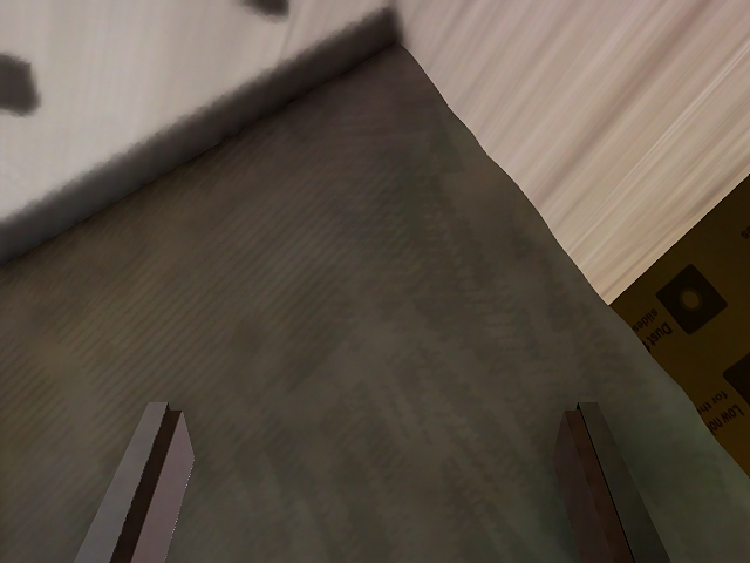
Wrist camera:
**Which way is the spot at (687,18), left or right of the gripper jaws?**
right

**Q: lateral offset of the spot at (590,100) from the end effector's fingertips. A rough figure will do.**
10 cm to the right

**gripper to the spot at (742,121): go left or go right?**
right

**What distance is the spot at (687,18) from the camera at? A rough figure will do.**
29 cm

**remaining gripper advance to the spot at (590,100)? A rough figure will do.**
21 cm

**In gripper-forward terms, how far away is the spot at (742,121) from the tips? A rough figure will do.**
32 cm

